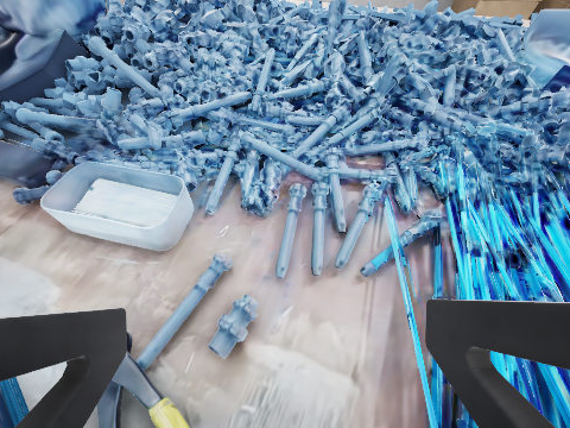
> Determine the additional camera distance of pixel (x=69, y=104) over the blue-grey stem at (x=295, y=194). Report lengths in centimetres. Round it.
~5 cm
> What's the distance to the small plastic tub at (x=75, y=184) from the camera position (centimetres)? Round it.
~23 cm
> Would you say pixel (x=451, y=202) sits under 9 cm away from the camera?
Nope
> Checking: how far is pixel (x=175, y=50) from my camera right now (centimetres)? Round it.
~29 cm
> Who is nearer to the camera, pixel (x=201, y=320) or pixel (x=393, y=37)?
Pixel (x=201, y=320)
